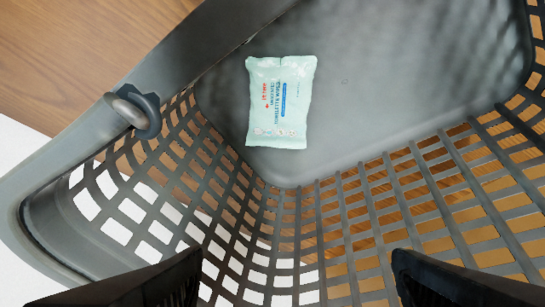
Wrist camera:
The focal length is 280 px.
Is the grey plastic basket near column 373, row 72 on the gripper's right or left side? right
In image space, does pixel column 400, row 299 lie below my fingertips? yes
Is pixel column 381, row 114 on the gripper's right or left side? right
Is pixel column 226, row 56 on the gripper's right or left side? left
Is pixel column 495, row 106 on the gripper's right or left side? right
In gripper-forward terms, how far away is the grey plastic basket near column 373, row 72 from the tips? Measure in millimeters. 228 millimeters
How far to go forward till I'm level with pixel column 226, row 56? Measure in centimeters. 24.1 centimeters
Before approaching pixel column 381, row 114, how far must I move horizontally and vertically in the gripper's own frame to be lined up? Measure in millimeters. right 134 millimeters and up 46 millimeters
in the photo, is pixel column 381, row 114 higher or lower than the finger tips higher
